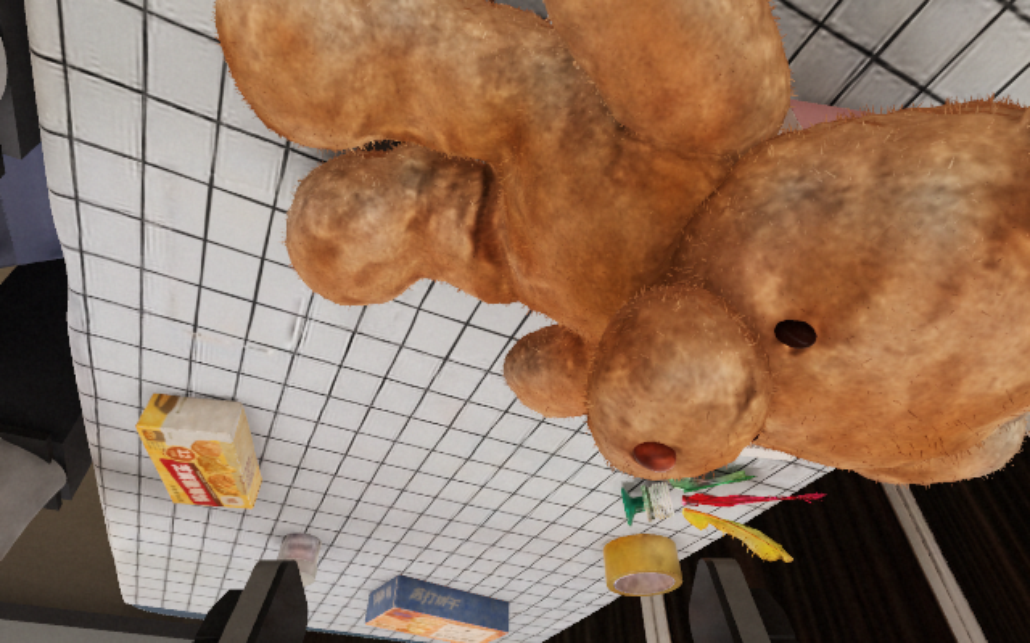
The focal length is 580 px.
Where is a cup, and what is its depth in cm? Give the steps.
Pixel: (300, 544)
Edges: (281, 544), (320, 550)
Apparent size = sqrt((320 - 281)^2 + (550 - 544)^2) = 39 px
True size: about 4.8 cm
Distance from the camera = focal length * true size / apparent size = 580 * 4.8 / 39 = 71.4 cm
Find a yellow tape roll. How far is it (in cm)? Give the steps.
Pixel: (638, 561)
Edges: (603, 565), (678, 565)
Apparent size = 678 - 603 = 75 px
True size: about 9.3 cm
Distance from the camera = focal length * true size / apparent size = 580 * 9.3 / 75 = 71.9 cm
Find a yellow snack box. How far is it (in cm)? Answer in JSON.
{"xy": [174, 438], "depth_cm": 51.1}
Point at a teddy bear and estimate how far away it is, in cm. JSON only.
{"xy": [683, 211], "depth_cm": 21.1}
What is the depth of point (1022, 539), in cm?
83.8
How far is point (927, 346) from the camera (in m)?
0.170
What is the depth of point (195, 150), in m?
0.346
